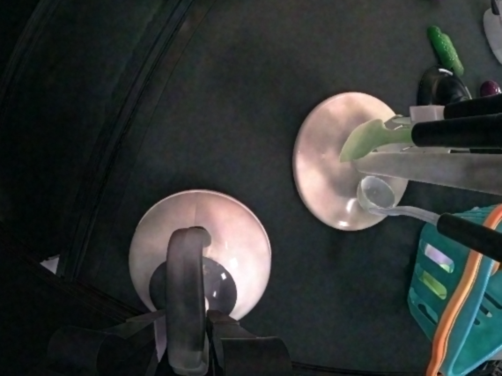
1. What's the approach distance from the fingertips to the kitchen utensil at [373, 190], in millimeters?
82
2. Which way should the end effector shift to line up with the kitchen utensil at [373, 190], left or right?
right
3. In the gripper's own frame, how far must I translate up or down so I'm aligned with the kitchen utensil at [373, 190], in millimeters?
72 up
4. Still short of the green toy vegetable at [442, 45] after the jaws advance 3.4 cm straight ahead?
Yes.
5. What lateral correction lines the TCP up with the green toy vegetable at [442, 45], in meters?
0.291 right
